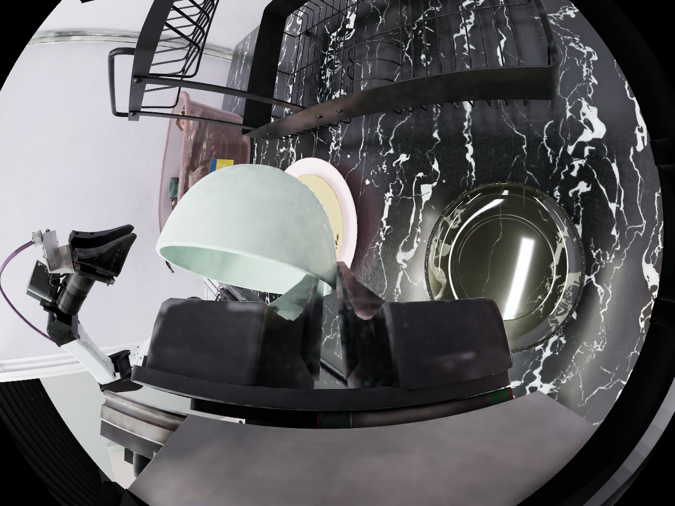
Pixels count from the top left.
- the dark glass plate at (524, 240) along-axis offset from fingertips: 3.3 centimetres
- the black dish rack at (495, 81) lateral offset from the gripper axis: 11.7 centimetres right
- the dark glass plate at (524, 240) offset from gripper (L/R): 17.1 centimetres right
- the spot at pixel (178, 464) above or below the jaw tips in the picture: below
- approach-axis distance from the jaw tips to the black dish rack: 8.6 centimetres
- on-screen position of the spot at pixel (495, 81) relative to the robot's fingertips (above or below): above
